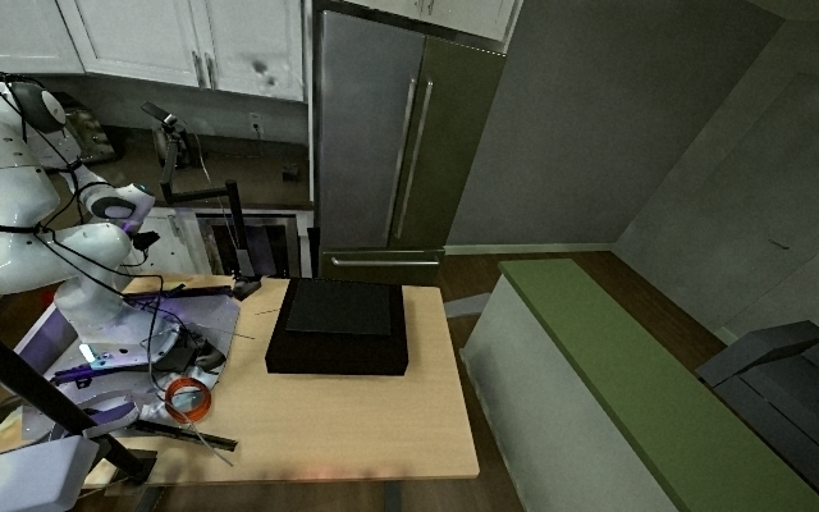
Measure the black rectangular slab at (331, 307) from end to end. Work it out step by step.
Real span ≈ 34.0 cm
Edge pixels: (291, 306), (388, 310)
Span in the image = √((388 − 291)² + (310 − 306)²) = 97 px
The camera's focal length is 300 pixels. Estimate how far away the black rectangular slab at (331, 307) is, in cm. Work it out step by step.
Distance = focal length × real span / span in the image = 300 × 34.0 / 97 = 105.2 cm
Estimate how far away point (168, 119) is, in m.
0.953
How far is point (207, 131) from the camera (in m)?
1.847
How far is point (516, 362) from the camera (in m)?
1.563
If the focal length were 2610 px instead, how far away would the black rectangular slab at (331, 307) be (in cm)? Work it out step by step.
Distance = focal length × real span / span in the image = 2610 × 34.0 / 97 = 914.8 cm
